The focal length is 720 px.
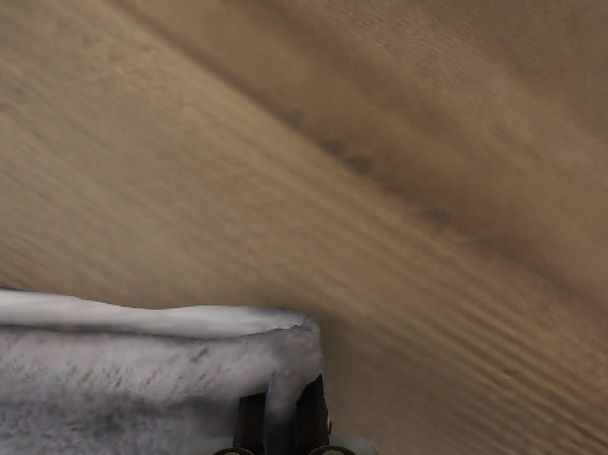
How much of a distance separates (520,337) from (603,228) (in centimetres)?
3.9

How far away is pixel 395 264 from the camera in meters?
0.203

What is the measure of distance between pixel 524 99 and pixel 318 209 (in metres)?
0.062

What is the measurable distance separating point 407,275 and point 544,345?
48mm

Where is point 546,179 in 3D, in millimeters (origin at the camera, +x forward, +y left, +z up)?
(200, -67, 13)

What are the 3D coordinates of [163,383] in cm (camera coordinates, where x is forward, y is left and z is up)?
(18.1, 3.6, -4.0)

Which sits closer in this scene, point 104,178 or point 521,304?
point 104,178

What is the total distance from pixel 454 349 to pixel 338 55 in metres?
0.092

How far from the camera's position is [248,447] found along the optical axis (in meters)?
0.161

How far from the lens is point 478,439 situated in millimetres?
221

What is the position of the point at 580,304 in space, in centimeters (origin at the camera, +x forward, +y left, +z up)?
(21.1, -8.1, -2.3)

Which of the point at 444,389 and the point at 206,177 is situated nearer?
the point at 206,177

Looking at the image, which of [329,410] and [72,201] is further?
[329,410]

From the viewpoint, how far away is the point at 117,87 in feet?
0.600

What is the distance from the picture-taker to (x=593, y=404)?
0.725 ft

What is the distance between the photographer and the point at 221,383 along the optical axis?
0.182 m

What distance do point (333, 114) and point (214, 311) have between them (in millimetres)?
64

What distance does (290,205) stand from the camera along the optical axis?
195 millimetres

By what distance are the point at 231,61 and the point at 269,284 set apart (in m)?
0.062

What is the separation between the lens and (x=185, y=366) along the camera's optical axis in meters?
0.183

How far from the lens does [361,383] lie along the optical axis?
0.212 m
